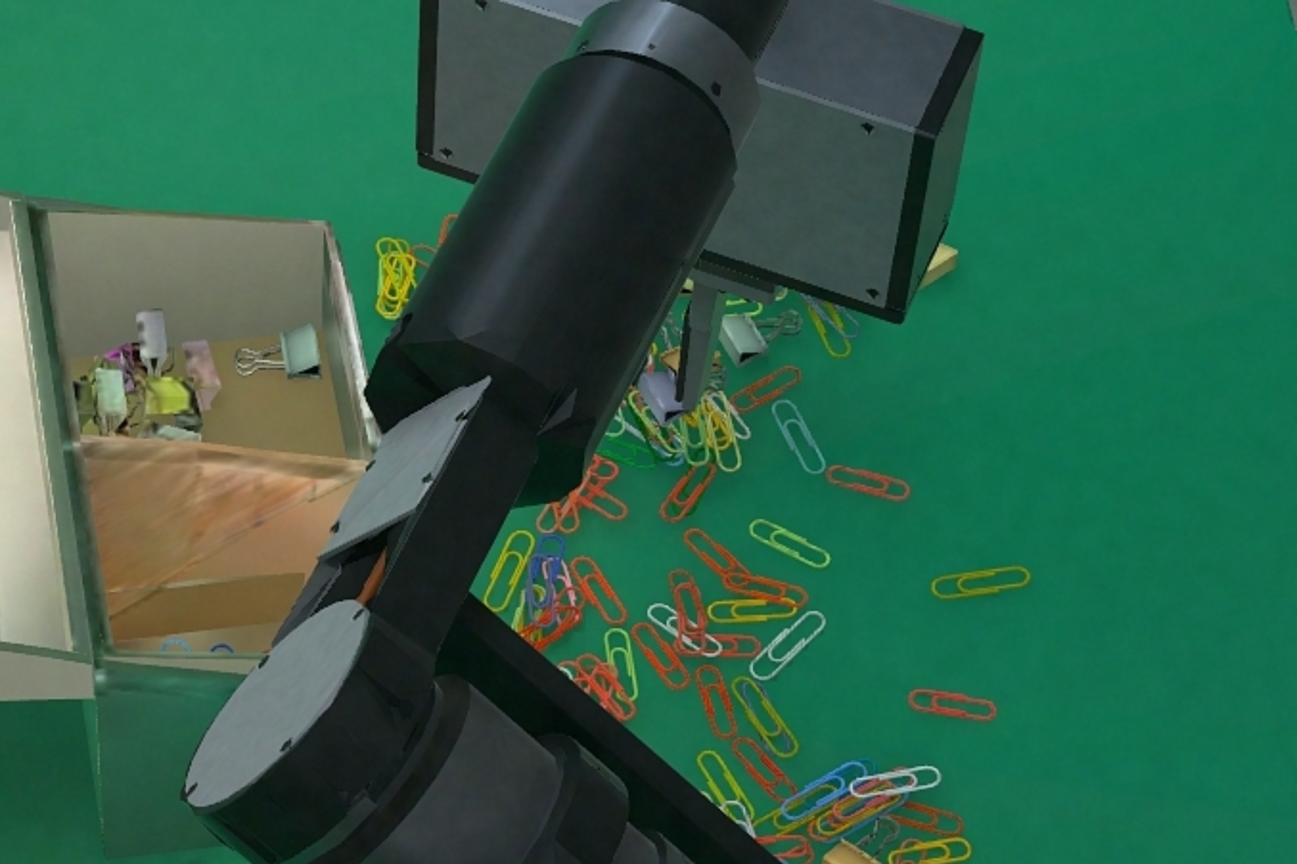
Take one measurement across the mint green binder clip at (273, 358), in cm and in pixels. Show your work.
True span: about 2.7 cm
Endpoints: (235, 365), (317, 351)
Apparent span = sqrt((317 - 235)^2 + (365 - 351)^2) = 83 px
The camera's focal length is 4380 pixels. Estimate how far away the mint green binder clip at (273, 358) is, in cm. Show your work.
Depth = focal length * true span / apparent span = 4380 * 2.7 / 83 = 142.5 cm
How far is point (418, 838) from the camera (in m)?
0.90
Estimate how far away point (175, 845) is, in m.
1.34
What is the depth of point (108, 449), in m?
1.30
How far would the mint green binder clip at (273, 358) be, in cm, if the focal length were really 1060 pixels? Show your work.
Depth = focal length * true span / apparent span = 1060 * 2.7 / 83 = 34.5 cm
